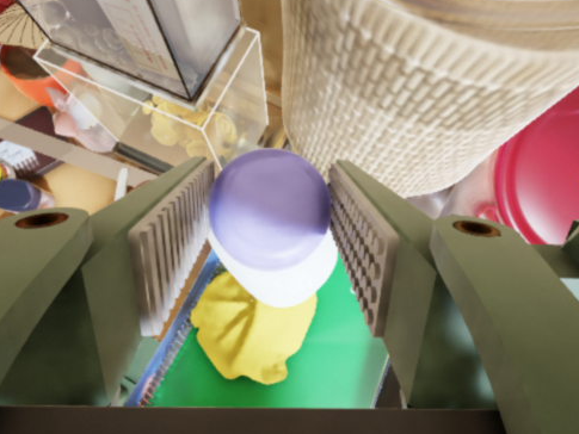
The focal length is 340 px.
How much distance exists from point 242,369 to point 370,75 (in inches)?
11.35

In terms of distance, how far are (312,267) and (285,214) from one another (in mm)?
29

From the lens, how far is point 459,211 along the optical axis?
0.347 m

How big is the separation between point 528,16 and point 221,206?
0.324 ft

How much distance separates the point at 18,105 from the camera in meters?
0.539

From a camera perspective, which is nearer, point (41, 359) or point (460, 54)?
point (41, 359)

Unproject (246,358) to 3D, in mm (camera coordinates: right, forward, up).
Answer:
(-42, 324, -136)

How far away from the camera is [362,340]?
362mm

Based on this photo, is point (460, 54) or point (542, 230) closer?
point (460, 54)

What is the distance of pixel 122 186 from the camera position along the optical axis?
482mm

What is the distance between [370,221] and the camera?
69mm

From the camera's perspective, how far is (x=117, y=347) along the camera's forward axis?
0.174 feet

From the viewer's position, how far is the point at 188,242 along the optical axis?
85mm

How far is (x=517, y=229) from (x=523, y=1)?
8.19 inches

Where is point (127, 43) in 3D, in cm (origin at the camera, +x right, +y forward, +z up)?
(-12.7, 26.3, 13.5)

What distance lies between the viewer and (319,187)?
0.112m

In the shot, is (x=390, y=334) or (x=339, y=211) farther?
(x=339, y=211)
